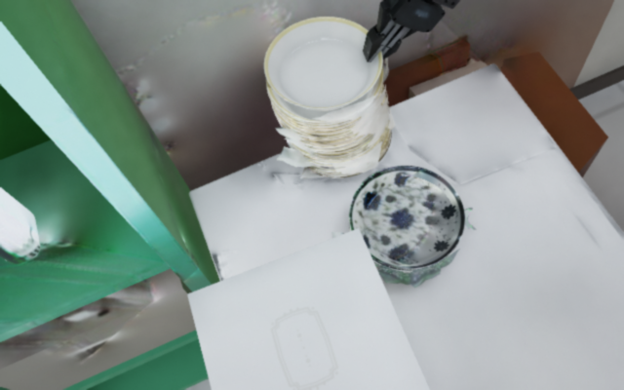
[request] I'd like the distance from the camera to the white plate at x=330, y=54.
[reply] 91.2 centimeters.
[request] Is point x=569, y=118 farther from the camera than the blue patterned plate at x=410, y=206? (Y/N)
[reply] Y.
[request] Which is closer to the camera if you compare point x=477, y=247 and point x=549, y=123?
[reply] Point x=477, y=247.
